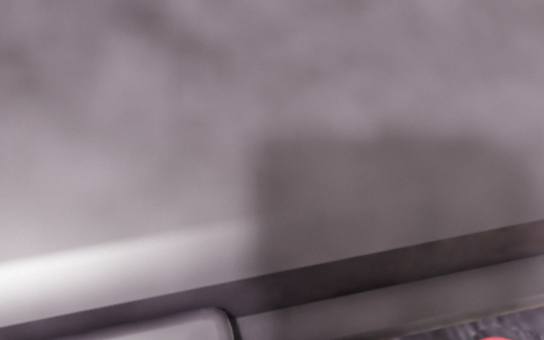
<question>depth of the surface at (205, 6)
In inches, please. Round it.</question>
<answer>From the viewpoint of this photo, the surface at (205, 6) is 3in away.</answer>
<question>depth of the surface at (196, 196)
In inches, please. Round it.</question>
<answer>From the viewpoint of this photo, the surface at (196, 196) is 3in away.</answer>
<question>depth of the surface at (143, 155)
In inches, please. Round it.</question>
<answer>From the viewpoint of this photo, the surface at (143, 155) is 3in away.</answer>
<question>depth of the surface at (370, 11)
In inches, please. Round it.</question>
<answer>From the viewpoint of this photo, the surface at (370, 11) is 3in away.</answer>
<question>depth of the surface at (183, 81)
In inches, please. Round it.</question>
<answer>From the viewpoint of this photo, the surface at (183, 81) is 3in away.</answer>
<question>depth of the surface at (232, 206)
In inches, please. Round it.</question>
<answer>From the viewpoint of this photo, the surface at (232, 206) is 3in away.</answer>
